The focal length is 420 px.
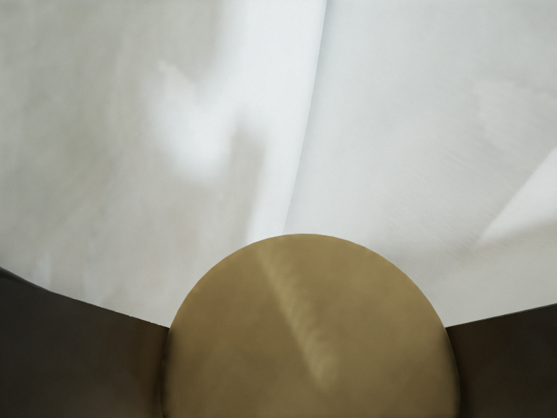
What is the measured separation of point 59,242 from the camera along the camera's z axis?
6.5 cm

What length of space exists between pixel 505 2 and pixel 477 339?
67 millimetres

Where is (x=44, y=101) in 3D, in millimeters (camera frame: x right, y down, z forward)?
(-30, -14, 53)

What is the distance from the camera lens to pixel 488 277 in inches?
5.67

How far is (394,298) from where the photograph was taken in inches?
3.06

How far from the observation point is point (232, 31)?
3.29 inches

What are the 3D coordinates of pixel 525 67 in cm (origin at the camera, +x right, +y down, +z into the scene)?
(5.3, -3.0, 9.0)

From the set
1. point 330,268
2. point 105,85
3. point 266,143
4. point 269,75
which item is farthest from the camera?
point 266,143

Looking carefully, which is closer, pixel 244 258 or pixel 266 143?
pixel 244 258

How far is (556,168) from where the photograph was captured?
10.1 centimetres

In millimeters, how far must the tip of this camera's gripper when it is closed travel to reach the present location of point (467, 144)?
71

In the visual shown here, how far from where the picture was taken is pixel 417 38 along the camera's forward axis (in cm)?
10.4

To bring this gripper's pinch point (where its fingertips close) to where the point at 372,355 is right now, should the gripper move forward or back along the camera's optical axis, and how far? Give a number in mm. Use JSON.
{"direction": "back", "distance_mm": 27}

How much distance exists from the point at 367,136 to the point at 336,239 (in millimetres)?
64

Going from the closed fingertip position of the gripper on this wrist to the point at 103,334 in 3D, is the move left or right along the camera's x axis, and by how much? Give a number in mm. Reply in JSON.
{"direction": "left", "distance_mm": 25}

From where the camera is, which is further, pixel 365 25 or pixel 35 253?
pixel 365 25

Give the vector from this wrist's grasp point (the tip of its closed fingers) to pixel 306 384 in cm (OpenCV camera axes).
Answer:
(0.1, -0.5, -3.0)

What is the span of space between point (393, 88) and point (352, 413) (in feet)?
0.29

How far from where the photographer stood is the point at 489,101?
10.0 cm

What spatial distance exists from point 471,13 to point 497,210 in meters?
0.05

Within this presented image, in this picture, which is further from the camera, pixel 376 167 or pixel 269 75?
pixel 376 167

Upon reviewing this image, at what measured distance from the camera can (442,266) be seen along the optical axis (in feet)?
0.49

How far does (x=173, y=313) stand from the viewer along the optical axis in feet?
0.41

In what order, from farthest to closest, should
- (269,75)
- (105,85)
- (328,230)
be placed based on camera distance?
(328,230) → (269,75) → (105,85)

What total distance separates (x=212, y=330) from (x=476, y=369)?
0.142 feet

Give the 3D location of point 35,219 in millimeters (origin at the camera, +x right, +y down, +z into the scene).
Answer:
(-34, 1, 59)

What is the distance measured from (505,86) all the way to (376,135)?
45 millimetres
